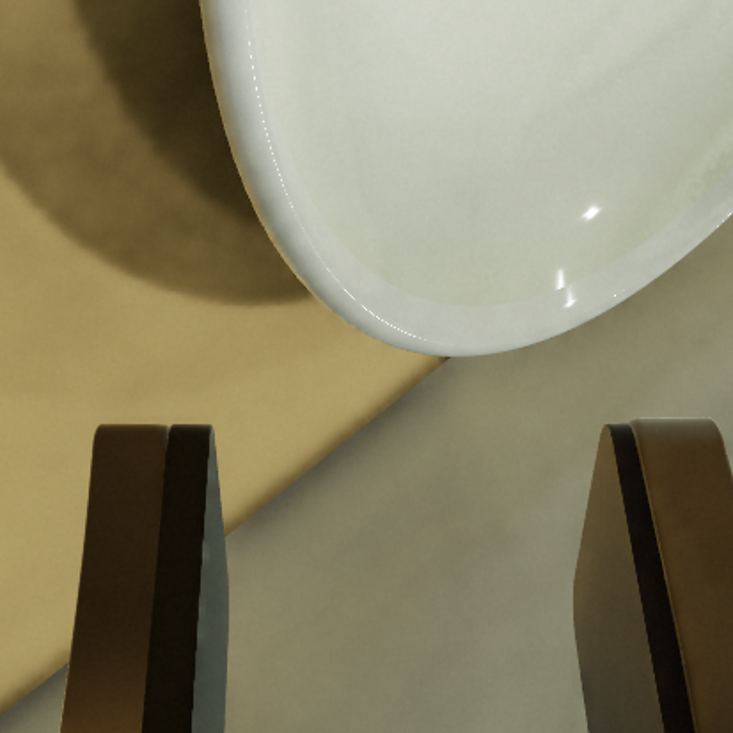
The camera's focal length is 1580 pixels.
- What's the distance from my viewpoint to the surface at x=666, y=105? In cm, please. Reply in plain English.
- The estimated depth of the surface at x=666, y=105 from the camera is 25.4 centimetres.
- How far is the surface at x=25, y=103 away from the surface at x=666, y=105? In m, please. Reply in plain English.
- The actual distance between the surface at x=25, y=103 and the surface at x=666, y=105 is close to 0.122 metres.
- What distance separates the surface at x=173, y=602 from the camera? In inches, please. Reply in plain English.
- The surface at x=173, y=602 is at a depth of 3.4 inches.
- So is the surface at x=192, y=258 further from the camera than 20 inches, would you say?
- No.
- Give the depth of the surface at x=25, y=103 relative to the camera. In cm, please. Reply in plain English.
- From the viewpoint of this photo, the surface at x=25, y=103 is 16.8 centimetres away.
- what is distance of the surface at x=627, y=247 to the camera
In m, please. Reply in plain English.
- From where the picture was taken, the surface at x=627, y=247 is about 0.249 metres away.
